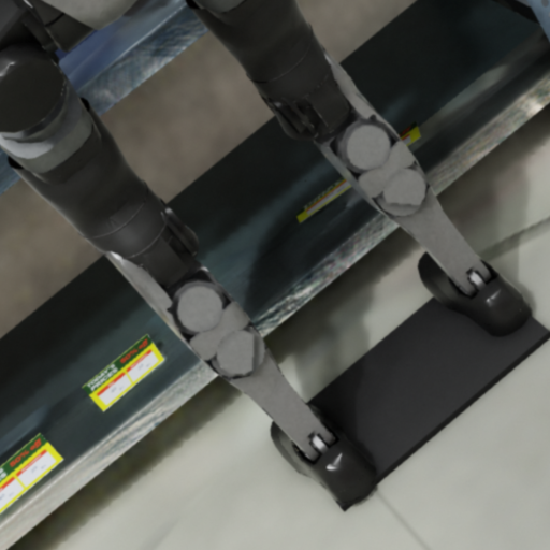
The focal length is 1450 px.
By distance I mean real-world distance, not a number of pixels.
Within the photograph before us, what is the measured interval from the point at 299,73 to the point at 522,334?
0.401 metres

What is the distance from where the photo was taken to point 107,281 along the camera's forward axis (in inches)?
80.80

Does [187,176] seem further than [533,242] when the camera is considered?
Yes

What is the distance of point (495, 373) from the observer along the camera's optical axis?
1.642 m

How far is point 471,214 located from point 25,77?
761 millimetres

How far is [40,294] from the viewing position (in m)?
2.143

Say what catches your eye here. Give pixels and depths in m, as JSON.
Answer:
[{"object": "long yellow strip", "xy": [314, 205], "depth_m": 1.896}, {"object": "small price tag", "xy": [10, 477], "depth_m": 1.849}]

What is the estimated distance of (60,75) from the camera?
1324 millimetres

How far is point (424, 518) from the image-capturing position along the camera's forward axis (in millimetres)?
1562

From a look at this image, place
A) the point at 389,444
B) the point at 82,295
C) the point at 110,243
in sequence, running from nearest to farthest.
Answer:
the point at 110,243 < the point at 389,444 < the point at 82,295

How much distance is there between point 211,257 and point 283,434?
1.058 ft

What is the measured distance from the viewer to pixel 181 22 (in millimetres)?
1604

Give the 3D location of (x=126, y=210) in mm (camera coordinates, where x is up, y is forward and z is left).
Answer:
(68, 1520, 156)

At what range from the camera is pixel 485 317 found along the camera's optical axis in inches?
65.81

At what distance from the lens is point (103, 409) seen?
1839 mm

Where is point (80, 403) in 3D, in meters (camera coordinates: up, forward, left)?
(-0.166, 1.881, 0.252)

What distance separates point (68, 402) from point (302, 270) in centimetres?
35.9

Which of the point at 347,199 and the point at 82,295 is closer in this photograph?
the point at 347,199
